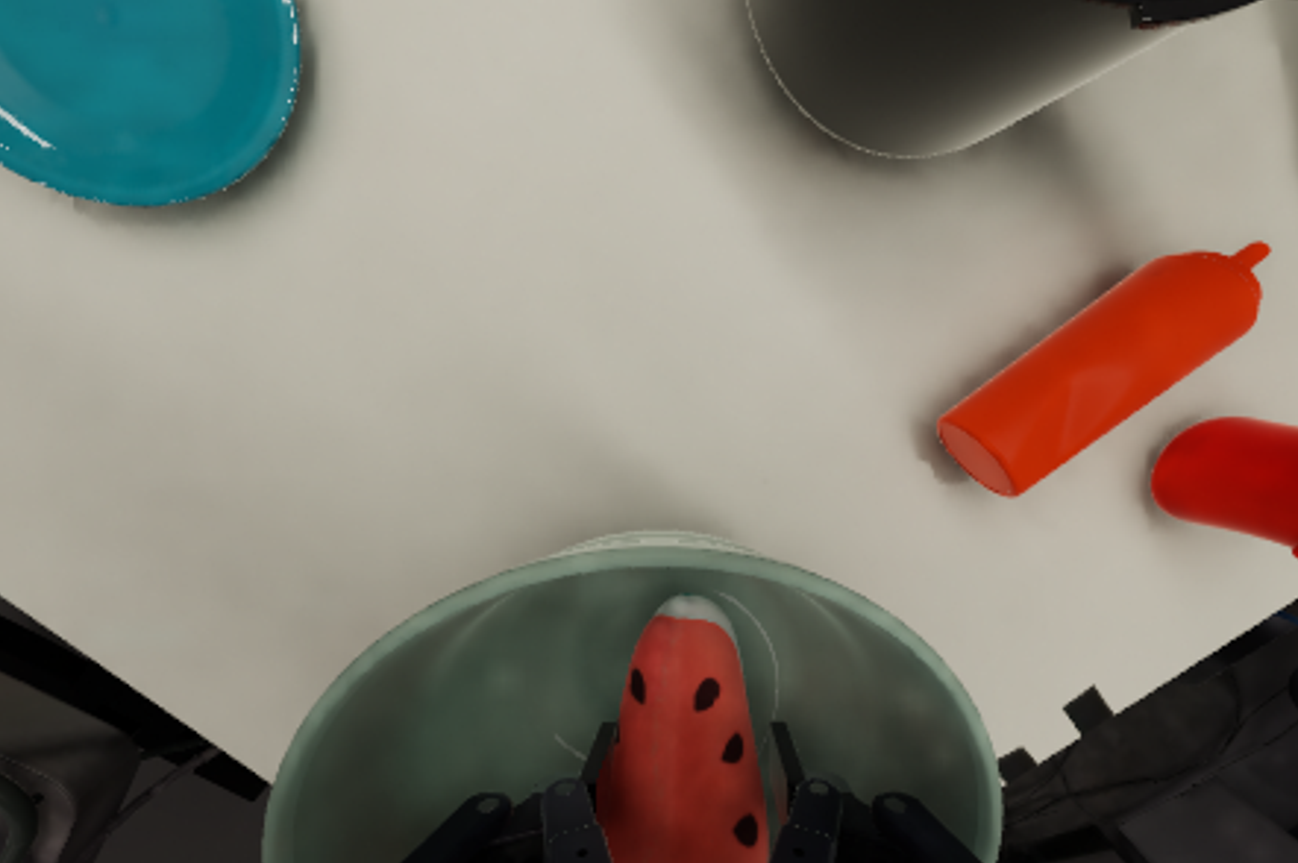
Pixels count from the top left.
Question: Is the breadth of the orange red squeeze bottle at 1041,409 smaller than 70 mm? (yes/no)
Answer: yes

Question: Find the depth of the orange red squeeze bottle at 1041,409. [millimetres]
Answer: Roughly 144 mm.

